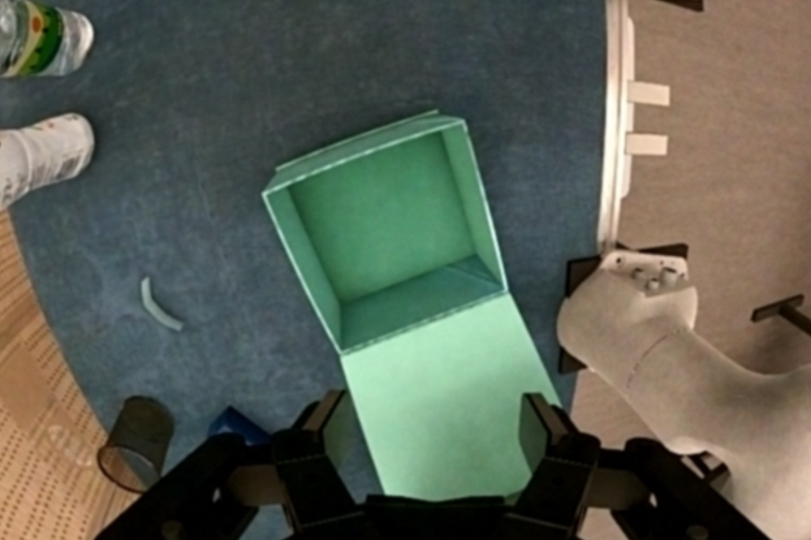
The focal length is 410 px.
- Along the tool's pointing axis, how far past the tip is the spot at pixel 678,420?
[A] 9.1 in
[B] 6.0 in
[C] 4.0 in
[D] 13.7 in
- [B] 6.0 in
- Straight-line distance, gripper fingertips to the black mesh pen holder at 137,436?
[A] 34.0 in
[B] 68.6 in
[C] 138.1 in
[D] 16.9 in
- [D] 16.9 in
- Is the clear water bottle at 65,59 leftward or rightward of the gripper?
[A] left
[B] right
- [A] left
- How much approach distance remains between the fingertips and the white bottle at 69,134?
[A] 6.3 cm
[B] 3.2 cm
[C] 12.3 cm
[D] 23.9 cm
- [C] 12.3 cm
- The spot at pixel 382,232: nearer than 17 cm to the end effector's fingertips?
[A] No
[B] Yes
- [A] No
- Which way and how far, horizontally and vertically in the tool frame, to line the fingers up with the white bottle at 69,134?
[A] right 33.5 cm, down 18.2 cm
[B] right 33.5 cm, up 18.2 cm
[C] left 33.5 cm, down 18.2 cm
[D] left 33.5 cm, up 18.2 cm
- [D] left 33.5 cm, up 18.2 cm
